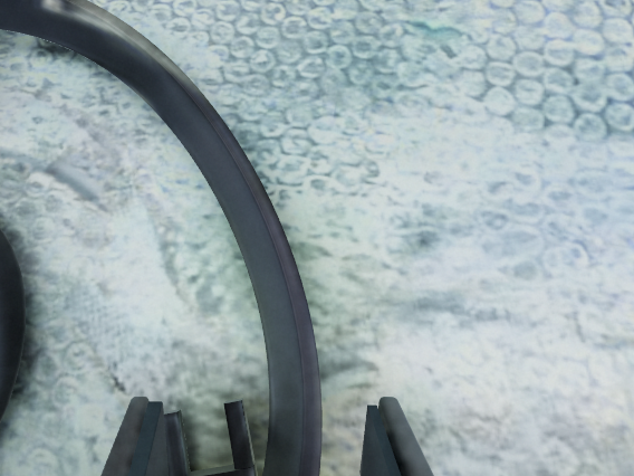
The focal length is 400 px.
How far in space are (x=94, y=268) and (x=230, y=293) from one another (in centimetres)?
5.0

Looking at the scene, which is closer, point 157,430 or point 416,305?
point 157,430

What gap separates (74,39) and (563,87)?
0.587 feet

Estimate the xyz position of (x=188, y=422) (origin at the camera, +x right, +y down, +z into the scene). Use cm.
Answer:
(-4.3, 5.6, 13.4)

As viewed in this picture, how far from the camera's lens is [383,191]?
0.478 ft

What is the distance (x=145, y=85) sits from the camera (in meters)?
0.13

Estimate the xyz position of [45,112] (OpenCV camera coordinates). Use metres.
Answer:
(-0.112, -0.051, 0.143)

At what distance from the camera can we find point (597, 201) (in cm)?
14.9

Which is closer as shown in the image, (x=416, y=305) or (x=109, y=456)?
(x=109, y=456)

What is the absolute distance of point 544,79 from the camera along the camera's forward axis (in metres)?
0.15

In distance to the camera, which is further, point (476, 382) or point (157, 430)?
point (476, 382)

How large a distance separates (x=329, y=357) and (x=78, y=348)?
0.08 m

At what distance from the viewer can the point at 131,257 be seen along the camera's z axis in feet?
0.45

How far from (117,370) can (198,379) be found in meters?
0.03

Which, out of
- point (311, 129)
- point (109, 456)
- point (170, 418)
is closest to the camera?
point (109, 456)

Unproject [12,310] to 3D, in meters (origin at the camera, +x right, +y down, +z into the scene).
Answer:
(-0.097, 0.023, 0.119)

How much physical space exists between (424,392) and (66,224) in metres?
0.13

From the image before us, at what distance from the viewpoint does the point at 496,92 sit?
0.15 m

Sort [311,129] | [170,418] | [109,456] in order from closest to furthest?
1. [109,456]
2. [170,418]
3. [311,129]

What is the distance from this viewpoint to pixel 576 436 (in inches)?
5.53

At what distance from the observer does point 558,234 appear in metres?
0.15

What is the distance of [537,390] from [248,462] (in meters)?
0.09

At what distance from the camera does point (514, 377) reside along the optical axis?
0.14 m
